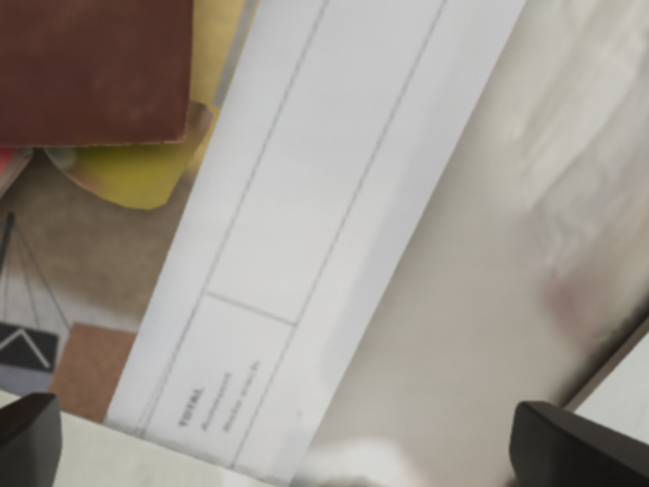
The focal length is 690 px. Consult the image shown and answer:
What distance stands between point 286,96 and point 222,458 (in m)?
0.09

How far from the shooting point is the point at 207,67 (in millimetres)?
141

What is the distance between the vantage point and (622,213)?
0.17 m

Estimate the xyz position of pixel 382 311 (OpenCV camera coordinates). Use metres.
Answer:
(0.014, 0.016, 0.168)

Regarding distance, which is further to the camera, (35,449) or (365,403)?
(365,403)

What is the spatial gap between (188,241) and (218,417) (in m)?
0.04

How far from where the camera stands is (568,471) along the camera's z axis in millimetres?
96

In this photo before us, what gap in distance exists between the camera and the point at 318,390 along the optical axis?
0.538 ft

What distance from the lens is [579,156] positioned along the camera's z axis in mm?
165

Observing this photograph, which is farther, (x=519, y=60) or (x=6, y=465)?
(x=519, y=60)

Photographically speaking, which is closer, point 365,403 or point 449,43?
point 449,43

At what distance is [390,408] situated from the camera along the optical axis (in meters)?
0.18

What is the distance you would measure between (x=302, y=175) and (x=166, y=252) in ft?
0.11

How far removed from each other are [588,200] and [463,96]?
42 mm

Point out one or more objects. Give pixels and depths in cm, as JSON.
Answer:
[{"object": "silver metal ruler", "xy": [143, 483], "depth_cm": 16.0}]

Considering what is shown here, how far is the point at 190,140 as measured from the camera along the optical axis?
0.14 m

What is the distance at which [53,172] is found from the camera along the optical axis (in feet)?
0.47

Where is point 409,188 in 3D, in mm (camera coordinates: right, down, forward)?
(18, -12, 155)
